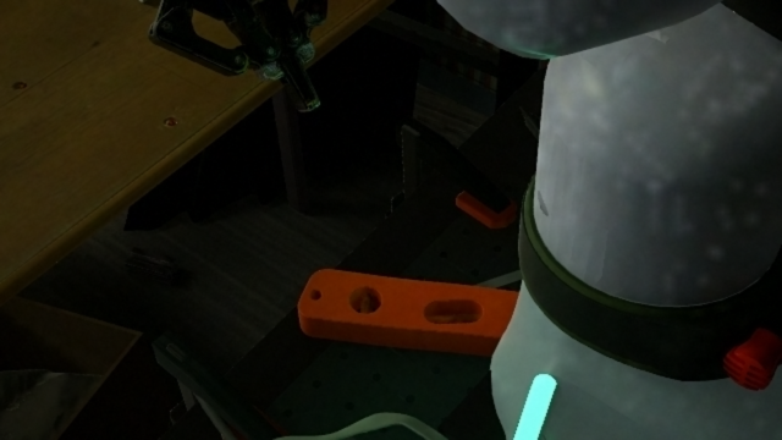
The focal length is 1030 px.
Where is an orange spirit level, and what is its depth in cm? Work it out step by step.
Pixel: (405, 311)
Edge pixels: (402, 348), (410, 280)
Size in pixels = √((410 - 402)² + (348 - 280)²) = 68 px
Real size ≈ 4.3 cm
Depth = focal length · real size / size in pixels = 1030 · 4.3 / 68 = 65.1 cm
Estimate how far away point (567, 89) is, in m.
0.40
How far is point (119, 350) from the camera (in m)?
1.44
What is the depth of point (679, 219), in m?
0.39
